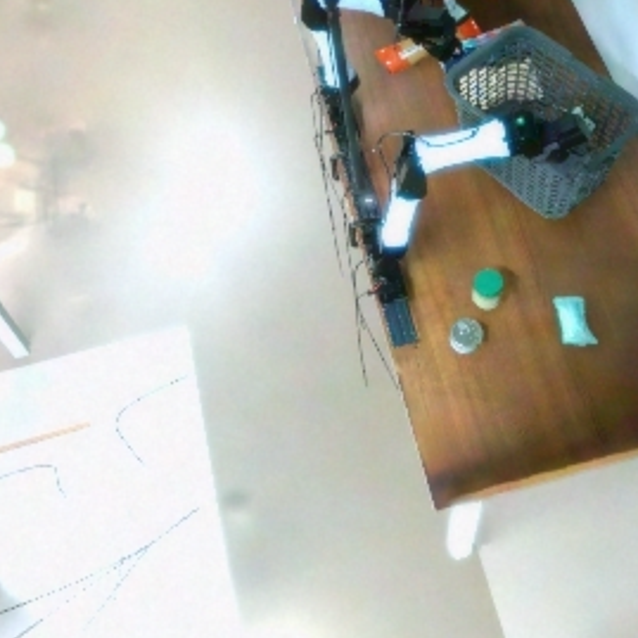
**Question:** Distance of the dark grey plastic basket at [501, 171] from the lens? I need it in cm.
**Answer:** 235 centimeters.

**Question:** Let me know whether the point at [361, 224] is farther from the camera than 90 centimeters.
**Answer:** Yes.

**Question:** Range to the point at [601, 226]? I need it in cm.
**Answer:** 228 centimeters.

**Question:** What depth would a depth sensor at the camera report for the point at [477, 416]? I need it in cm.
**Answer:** 210 centimeters.

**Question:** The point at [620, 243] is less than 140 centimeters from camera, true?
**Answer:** No.

